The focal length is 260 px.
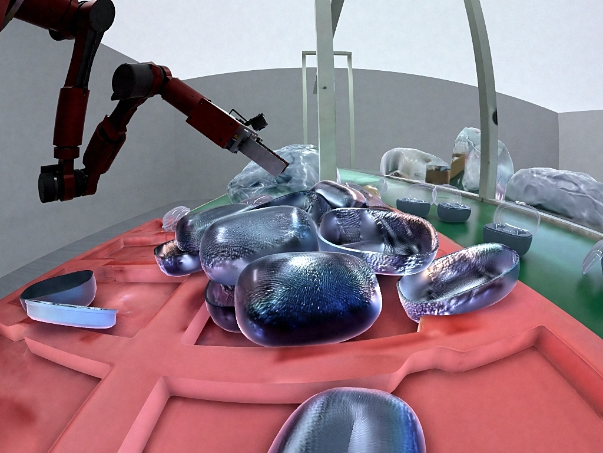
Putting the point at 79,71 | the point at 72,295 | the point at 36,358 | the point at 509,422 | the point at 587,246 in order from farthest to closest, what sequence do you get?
the point at 79,71
the point at 587,246
the point at 72,295
the point at 36,358
the point at 509,422

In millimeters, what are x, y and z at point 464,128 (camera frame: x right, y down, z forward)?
(604, -360, 798)

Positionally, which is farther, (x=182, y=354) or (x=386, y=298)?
(x=386, y=298)

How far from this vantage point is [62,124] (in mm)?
351

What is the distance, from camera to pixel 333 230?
15.2cm

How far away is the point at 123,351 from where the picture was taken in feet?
0.273

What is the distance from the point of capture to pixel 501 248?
0.110 m

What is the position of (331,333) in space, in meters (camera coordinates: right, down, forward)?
(0.011, 0.040, 0.093)

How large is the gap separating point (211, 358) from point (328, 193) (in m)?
0.171

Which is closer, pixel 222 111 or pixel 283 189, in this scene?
pixel 222 111

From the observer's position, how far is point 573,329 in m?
0.061

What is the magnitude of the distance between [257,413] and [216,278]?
2.76 inches

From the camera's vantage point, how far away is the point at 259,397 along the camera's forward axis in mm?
74

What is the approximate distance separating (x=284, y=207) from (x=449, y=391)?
0.113m

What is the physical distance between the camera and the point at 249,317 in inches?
3.51

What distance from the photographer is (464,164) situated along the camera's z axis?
0.770m

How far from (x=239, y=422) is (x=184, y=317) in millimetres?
61
